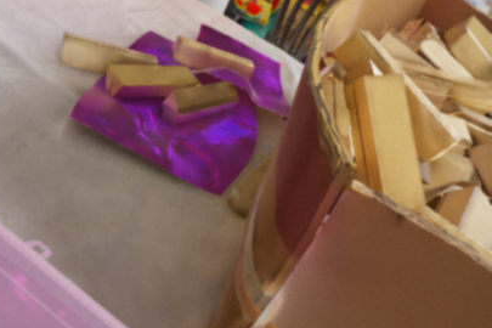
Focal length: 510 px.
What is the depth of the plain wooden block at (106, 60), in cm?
52.6
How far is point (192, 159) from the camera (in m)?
0.47
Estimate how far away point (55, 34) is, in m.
0.52
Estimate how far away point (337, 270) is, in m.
0.21
